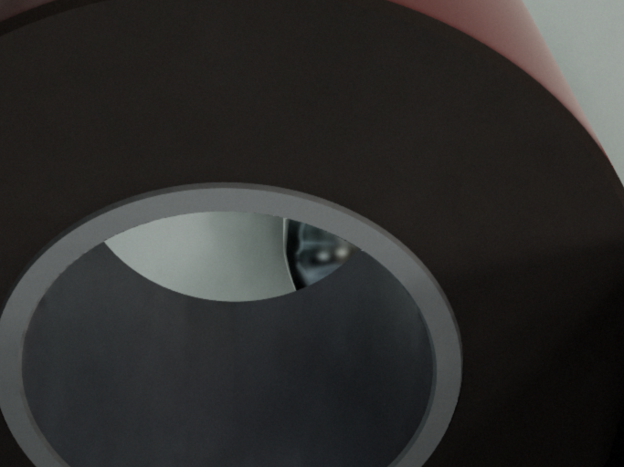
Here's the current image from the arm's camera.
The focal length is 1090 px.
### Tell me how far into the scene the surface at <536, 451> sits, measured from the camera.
2.9 in

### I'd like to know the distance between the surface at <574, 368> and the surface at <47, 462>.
1.4 in

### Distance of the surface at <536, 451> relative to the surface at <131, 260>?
7.4 in

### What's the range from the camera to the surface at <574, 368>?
2.7 in

